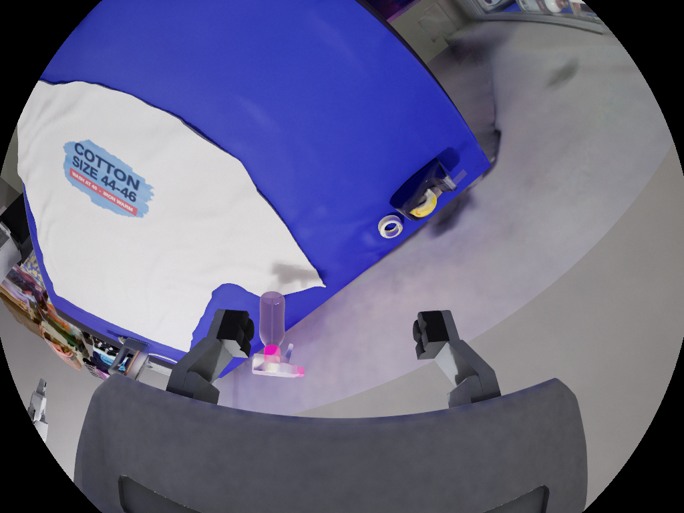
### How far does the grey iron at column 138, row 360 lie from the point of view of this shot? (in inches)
Around 21.9 inches.

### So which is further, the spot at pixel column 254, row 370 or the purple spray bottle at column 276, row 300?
The purple spray bottle at column 276, row 300, by depth.

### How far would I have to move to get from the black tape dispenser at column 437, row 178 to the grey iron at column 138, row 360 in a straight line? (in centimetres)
96.9 centimetres or so.

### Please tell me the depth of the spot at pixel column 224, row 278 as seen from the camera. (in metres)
0.441 metres, roughly.

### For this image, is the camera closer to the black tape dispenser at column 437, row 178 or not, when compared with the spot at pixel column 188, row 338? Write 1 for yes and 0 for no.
1

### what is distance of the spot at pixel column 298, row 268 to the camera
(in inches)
Close to 17.8 inches.

